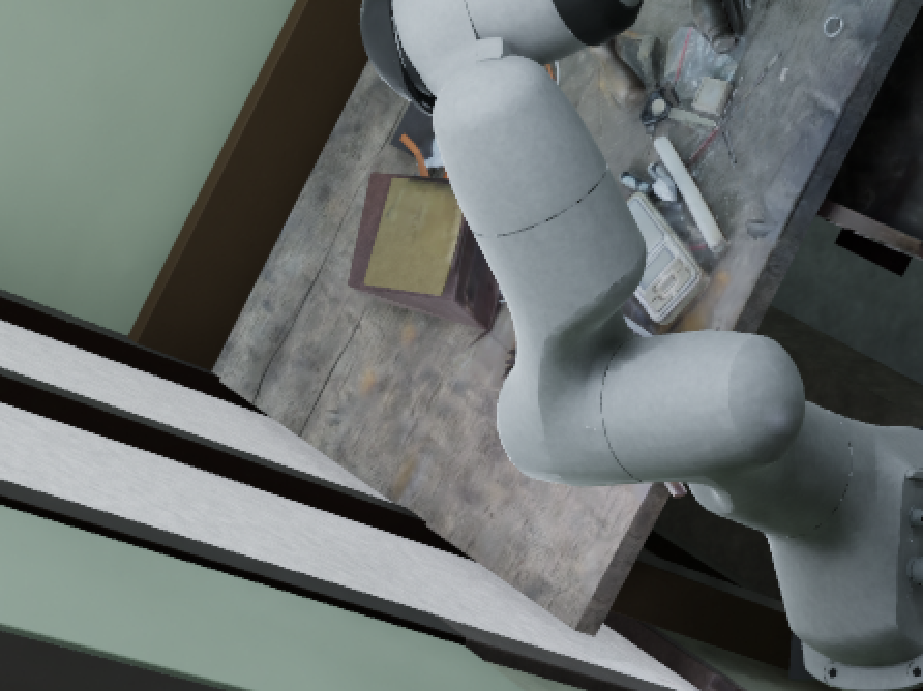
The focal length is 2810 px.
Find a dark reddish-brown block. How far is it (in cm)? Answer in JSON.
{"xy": [474, 296], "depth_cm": 268.6}
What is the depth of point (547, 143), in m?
1.991
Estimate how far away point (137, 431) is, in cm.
245.4
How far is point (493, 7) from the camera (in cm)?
202.0
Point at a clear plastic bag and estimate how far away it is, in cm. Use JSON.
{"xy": [698, 56], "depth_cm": 263.1}
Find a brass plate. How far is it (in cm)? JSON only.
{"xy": [419, 230], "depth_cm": 270.9}
